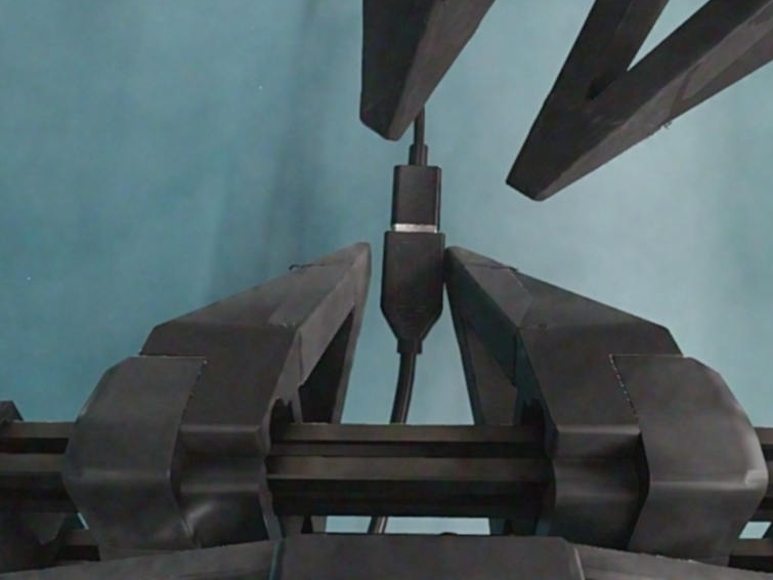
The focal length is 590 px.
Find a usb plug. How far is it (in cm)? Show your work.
Pixel: (414, 182)
Edges: (392, 185), (441, 188)
Span in the image = sqrt((441 - 392)^2 + (188 - 185)^2) = 49 px
Physical span: about 1.4 cm
Depth = focal length * physical span / span in the image = 590 * 1.4 / 49 = 16.9 cm
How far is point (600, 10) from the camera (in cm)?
14.4
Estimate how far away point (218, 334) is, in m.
0.093
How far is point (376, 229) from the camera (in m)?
0.208
